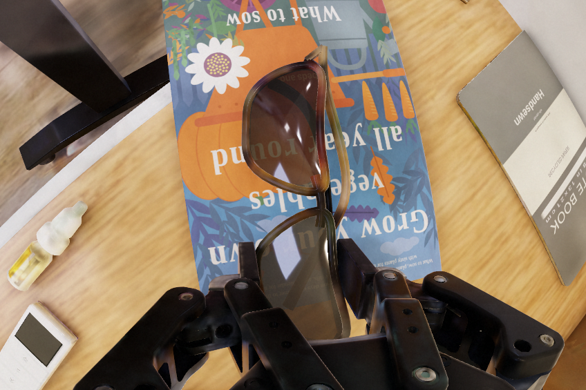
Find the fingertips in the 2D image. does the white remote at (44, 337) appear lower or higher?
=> In the 2D image, the white remote at (44, 337) appears lower than the fingertips.
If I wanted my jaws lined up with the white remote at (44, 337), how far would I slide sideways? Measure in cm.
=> 16.8 cm to the left to line up with the white remote at (44, 337).
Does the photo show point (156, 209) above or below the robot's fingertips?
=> Point (156, 209) appears above the robot's fingertips in the photo.
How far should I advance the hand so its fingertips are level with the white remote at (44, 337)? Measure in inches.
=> Still 1.6 in.
